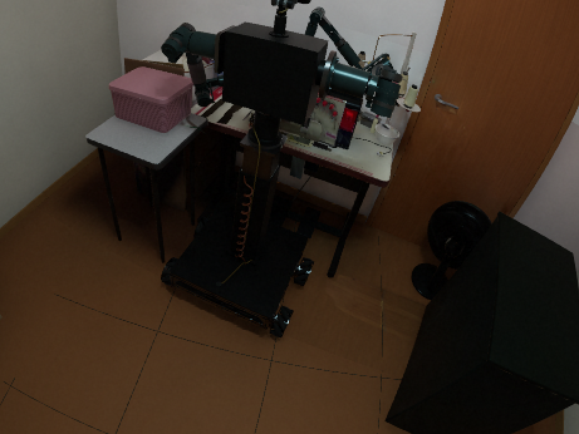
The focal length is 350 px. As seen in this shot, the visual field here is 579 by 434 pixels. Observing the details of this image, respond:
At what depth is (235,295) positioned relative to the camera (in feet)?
5.314

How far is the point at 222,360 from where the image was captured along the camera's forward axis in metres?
1.634

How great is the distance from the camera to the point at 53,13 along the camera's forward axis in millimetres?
1490

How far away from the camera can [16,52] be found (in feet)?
4.497

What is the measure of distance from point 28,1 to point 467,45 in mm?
2399

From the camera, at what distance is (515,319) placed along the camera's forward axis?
1.086 meters

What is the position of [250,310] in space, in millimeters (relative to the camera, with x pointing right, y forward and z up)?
(-170, 1590, -436)

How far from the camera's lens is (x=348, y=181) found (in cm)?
205.7

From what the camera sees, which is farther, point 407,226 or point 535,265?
point 407,226

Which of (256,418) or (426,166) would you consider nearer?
(256,418)

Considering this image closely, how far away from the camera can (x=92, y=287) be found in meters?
1.722

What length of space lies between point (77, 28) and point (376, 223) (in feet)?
8.045

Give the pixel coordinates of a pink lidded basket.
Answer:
[141,79]

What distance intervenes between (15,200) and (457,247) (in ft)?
8.985

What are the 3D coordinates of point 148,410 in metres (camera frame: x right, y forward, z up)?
(-0.598, 1.366, -0.919)

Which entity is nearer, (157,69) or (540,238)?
(540,238)

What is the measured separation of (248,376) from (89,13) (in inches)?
95.54

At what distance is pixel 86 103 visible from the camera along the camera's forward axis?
2127mm
